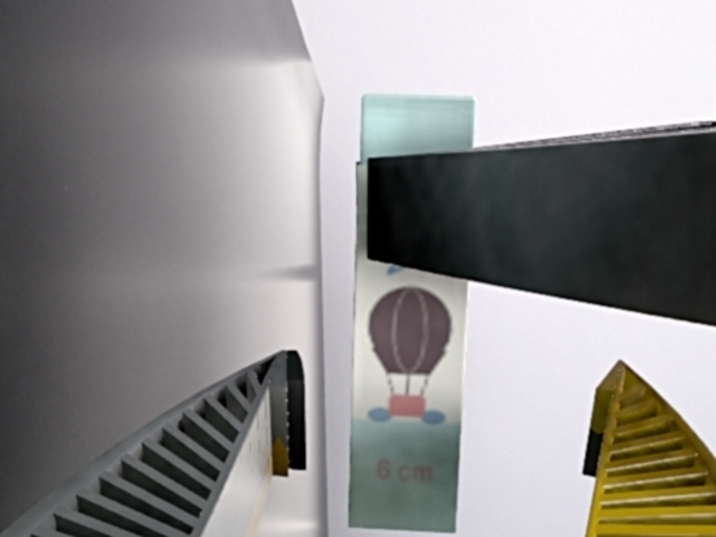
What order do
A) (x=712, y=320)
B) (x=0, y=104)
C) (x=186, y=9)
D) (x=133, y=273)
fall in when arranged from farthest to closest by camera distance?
1. (x=186, y=9)
2. (x=133, y=273)
3. (x=0, y=104)
4. (x=712, y=320)

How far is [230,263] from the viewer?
37.4 centimetres

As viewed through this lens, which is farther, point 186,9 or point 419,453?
point 186,9

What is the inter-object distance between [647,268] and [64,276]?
0.162m

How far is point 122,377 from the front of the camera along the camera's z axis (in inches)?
9.42

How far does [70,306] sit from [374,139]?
0.133 metres

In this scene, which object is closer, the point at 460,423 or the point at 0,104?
the point at 460,423

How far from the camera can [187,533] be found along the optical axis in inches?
3.04

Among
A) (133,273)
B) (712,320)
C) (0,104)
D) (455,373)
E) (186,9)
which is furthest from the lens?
(186,9)

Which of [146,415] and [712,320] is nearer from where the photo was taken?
[712,320]

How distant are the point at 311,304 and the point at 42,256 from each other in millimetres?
412

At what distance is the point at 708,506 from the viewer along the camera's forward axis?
3.25 inches

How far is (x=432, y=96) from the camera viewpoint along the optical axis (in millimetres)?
101

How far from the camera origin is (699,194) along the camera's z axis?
78 millimetres

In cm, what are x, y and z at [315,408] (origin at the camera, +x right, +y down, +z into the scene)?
(-3.1, 10.3, 59.0)

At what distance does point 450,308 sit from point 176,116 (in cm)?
22.6

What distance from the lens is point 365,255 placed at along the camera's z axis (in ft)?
0.344

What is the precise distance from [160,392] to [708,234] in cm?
22.1

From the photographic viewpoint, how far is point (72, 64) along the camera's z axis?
0.218 meters

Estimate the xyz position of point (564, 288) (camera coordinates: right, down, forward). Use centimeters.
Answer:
(2.2, 0.2, 8.6)

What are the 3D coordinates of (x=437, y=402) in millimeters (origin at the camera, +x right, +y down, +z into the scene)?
(11, 18, 108)

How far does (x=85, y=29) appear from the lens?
0.749ft

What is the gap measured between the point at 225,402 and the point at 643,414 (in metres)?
0.054
